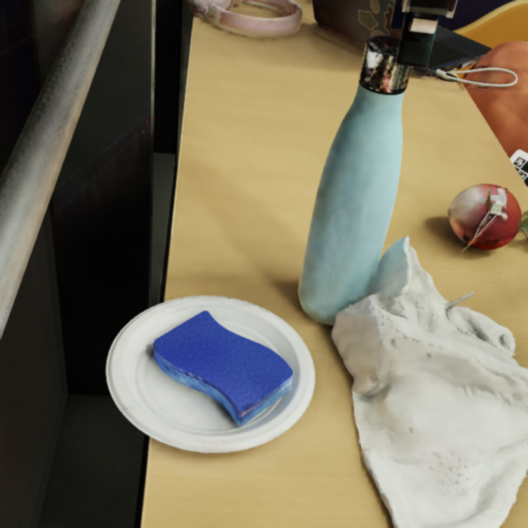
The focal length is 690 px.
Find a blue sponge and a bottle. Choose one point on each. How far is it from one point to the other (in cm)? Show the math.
Blue sponge: at (236, 369), depth ≈ 56.2 cm
Bottle: at (367, 185), depth ≈ 55.2 cm
Gap across the image ≈ 18.3 cm
Depth gap = 56.2 - 55.2 = 1.0 cm
Distance = √(gap across the image² + depth gap²) = √(18.3² + 1.0²) = 18.3 cm
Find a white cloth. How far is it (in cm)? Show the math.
Pixel: (435, 469)
Edges: (353, 407), (518, 365)
Size in pixels = √((518 - 353)² + (407 - 365)²) = 170 px
Real size ≈ 13.6 cm
Depth = focal length · real size / size in pixels = 690 · 13.6 / 170 = 55.2 cm
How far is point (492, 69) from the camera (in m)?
1.16
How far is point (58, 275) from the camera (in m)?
1.24
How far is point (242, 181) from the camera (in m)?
0.84
